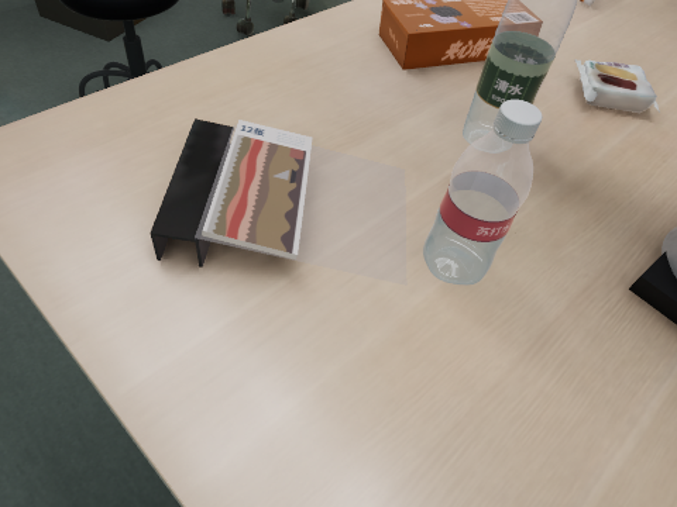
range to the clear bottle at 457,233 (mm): 431
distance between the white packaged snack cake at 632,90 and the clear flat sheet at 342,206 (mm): 442
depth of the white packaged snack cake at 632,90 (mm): 676
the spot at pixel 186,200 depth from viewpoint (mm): 463
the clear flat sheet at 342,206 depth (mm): 510
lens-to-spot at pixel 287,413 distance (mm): 389
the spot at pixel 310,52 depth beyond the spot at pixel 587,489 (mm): 334
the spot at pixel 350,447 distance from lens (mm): 379
